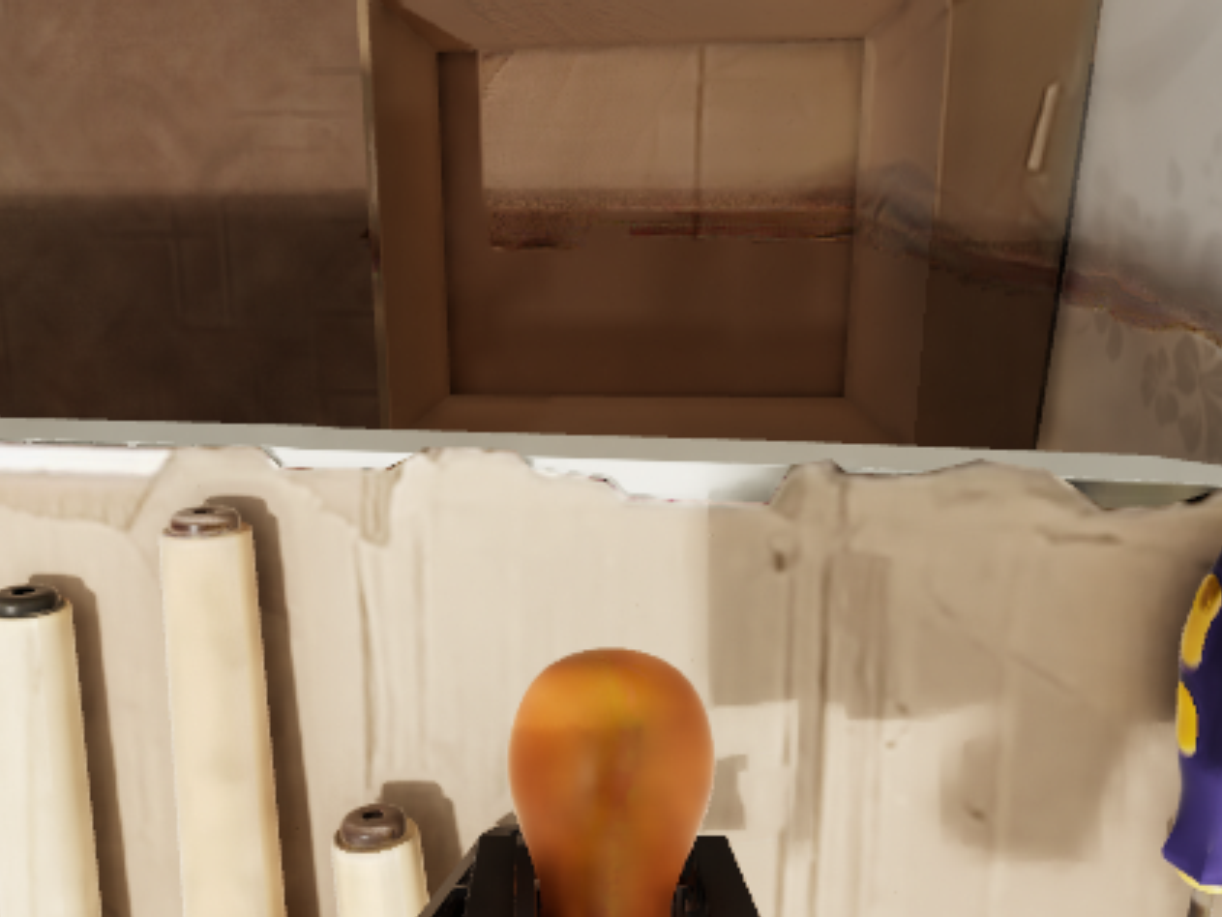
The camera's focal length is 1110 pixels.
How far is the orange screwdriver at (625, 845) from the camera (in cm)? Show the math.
True size ≈ 2.4 cm
Opposite edges: (529, 845), (692, 845)
Size in pixels = 692 − 529 = 163 px
Distance from the camera = focal length × true size ÷ size in pixels = 1110 × 2.4 ÷ 163 = 16.3 cm
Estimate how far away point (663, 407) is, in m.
1.029
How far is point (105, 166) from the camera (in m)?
1.119
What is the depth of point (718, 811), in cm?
29.8
